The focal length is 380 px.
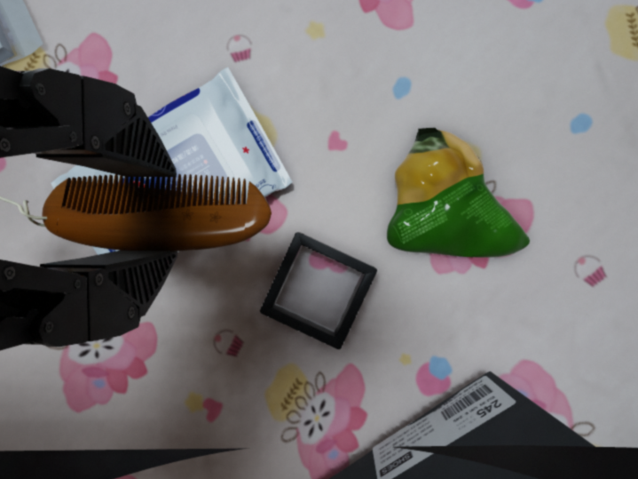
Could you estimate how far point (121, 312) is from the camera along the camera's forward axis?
0.482 feet

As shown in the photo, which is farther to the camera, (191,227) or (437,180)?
(437,180)

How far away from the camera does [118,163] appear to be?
0.497ft

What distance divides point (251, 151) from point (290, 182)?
39 millimetres

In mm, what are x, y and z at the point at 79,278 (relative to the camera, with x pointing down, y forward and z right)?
(12, 120, -77)

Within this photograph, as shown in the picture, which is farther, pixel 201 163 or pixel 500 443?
pixel 201 163

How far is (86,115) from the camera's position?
124mm

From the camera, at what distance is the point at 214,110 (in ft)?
0.942

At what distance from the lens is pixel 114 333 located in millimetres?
142

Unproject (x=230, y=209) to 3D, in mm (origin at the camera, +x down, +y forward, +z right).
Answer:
(-16, 190, -45)

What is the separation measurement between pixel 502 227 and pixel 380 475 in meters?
0.196

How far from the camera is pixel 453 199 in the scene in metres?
0.290

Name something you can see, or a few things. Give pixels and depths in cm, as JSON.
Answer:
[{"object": "brown wooden comb", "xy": [124, 226], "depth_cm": 18.9}]

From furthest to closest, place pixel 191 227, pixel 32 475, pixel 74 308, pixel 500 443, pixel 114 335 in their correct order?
pixel 500 443
pixel 191 227
pixel 114 335
pixel 74 308
pixel 32 475

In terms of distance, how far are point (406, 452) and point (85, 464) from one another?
27.7cm

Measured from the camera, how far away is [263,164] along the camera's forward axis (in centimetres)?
29.7

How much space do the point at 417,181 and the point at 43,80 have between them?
24.2 cm

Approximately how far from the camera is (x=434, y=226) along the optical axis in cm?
29.3
